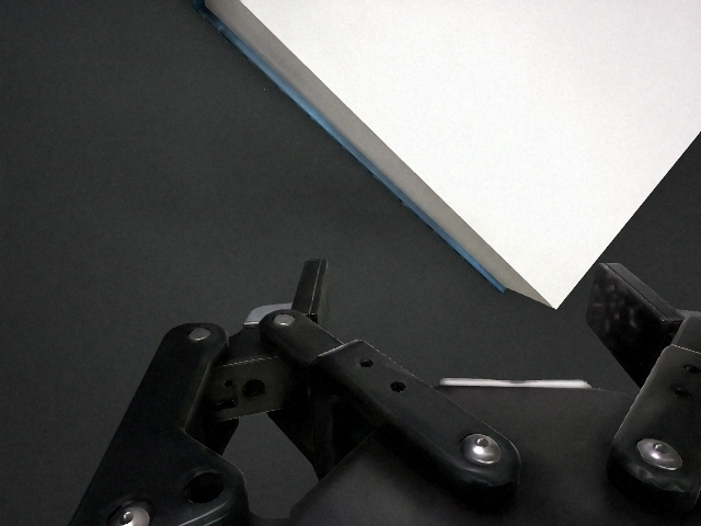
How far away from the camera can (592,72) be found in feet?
0.709

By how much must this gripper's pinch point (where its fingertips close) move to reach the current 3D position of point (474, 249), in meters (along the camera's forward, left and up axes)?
(0.076, -0.027, 0.010)

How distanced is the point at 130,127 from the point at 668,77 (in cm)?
24.0

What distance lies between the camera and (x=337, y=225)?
24.3cm

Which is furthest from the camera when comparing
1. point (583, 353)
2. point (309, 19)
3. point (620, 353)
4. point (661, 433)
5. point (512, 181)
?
point (583, 353)

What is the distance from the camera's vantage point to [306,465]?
0.897 ft

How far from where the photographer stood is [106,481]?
0.074m

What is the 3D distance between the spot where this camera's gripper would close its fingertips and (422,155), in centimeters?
5.6

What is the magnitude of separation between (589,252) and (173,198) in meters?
0.196

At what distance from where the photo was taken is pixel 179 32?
20.1cm

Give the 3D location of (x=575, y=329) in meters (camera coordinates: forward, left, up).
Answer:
(0.308, -0.140, -0.041)

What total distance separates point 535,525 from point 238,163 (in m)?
0.188

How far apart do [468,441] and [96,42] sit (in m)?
0.201

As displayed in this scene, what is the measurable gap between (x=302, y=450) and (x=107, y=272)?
5.75 inches

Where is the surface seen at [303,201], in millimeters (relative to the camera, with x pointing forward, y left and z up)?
(235, 22, 29)

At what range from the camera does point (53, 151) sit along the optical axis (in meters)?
0.198

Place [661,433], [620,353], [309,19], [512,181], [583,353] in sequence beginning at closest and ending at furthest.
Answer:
[661,433] < [620,353] < [309,19] < [512,181] < [583,353]

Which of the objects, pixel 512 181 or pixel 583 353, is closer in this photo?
pixel 512 181

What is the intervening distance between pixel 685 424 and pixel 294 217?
0.182 m

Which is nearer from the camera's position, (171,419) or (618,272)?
(171,419)

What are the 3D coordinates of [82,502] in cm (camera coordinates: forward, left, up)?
(7.0, 3.8, -3.4)

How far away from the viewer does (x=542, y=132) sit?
8.52 inches

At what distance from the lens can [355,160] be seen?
0.778 ft

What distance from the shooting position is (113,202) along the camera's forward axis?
21.0 centimetres

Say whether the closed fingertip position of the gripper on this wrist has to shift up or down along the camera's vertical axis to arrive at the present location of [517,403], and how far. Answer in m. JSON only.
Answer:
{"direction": "down", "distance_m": 0.023}

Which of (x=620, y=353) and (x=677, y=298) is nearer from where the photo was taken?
(x=620, y=353)

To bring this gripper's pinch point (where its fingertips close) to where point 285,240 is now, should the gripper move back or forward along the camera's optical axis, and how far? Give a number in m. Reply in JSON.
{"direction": "forward", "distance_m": 0.065}
